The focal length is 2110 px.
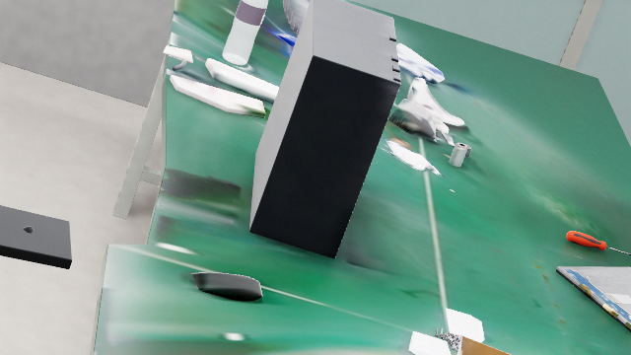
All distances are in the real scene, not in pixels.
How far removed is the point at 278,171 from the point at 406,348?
1.394ft

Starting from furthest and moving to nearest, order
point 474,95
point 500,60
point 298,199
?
point 500,60 → point 474,95 → point 298,199

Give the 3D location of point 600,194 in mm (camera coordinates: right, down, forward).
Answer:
(645, 39, 4760)

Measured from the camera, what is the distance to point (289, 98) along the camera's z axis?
3919mm

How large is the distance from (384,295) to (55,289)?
4.935 feet

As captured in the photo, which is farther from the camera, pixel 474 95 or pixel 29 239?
pixel 474 95

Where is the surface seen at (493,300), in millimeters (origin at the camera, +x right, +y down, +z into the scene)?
(335, 231, 3966)

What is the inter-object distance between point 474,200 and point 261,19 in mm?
661

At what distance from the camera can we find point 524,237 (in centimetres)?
433.7

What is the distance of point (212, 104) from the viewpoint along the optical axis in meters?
4.419

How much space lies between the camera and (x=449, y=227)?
13.916 feet

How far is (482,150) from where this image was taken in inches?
187.58

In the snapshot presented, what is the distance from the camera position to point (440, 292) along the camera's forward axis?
391.3 centimetres

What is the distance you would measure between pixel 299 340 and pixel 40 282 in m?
1.728

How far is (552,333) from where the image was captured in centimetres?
391.3

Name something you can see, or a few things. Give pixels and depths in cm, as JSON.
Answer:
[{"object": "water bottle", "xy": [253, 13], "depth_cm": 467.6}, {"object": "black computer equipment", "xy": [334, 112], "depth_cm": 378.0}, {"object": "white tissue", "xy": [407, 155], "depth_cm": 453.9}]

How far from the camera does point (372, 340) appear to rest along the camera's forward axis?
3.612m

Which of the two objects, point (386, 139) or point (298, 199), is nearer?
point (298, 199)
